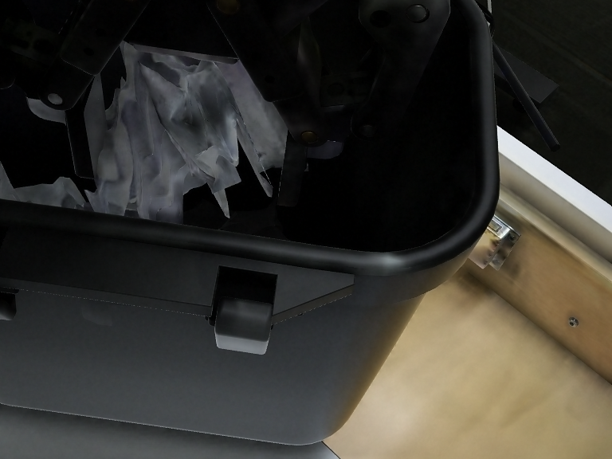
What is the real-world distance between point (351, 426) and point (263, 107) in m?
0.277

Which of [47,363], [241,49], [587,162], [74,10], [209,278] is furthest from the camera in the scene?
[587,162]

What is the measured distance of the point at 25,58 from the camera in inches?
9.45

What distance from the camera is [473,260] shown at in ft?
1.800

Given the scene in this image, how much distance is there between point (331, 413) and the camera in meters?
0.291

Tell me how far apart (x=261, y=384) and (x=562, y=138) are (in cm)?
148.7

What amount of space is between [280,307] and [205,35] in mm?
84

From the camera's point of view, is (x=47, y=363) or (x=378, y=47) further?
(x=47, y=363)

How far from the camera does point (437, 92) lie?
0.275 metres

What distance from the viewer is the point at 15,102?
32.0cm

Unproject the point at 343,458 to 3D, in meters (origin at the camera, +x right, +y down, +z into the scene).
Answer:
(0.023, 0.144, 0.497)

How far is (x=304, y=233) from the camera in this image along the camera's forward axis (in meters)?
0.379

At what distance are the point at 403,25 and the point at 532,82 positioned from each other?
1.455 m

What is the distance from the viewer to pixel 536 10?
184.5 cm

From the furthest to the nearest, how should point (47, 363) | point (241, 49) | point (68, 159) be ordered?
1. point (68, 159)
2. point (47, 363)
3. point (241, 49)

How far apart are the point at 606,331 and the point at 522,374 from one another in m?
0.063

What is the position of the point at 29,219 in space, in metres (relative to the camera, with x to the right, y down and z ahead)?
(-0.066, -0.002, 0.187)

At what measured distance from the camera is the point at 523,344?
0.557 metres

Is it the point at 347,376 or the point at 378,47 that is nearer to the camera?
the point at 378,47

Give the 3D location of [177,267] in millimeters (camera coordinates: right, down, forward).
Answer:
(-31, 9, 187)

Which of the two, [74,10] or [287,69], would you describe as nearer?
[287,69]

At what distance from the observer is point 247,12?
205 millimetres

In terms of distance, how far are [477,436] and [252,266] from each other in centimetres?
37.0
